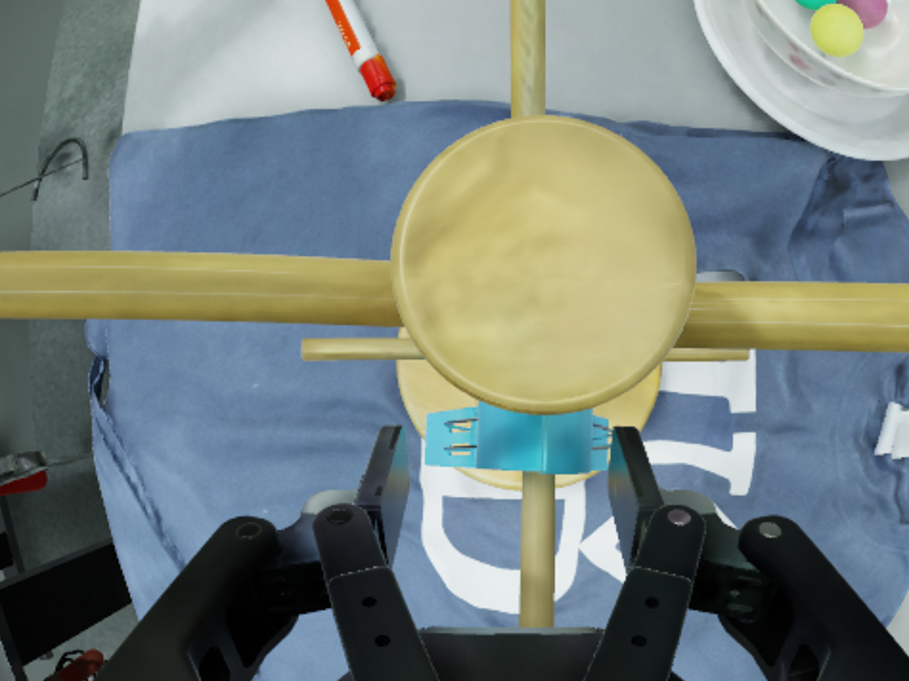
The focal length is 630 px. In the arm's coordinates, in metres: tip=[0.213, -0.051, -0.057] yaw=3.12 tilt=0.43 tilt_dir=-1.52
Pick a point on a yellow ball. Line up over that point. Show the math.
Yellow ball: at (831, 21)
Spot straight below the gripper: (512, 435)
Gap right in the picture ≈ 0.210 m
Gap up in the picture ≈ 0.258 m
Picture right, in the arm's axes = (cos(yaw), sin(yaw)) = (cos(3.12), sin(3.12)) = (-1.000, 0.022)
Picture up, in the arm's axes = (-sin(yaw), cos(yaw)) = (-0.022, -1.000)
Move = gap right · picture right + gap up · picture up = 0.210 · (-1.000, 0.022) + 0.258 · (-0.022, -1.000) = (-0.216, -0.253) m
Target = tip + move = (0.213, -0.051) + (-0.216, -0.253) = (-0.003, -0.304) m
Length of the move = √((-0.216)² + (-0.253)²) = 0.333 m
Already lined up (within 0.02 m)? 0.333 ≥ 0.02, so no
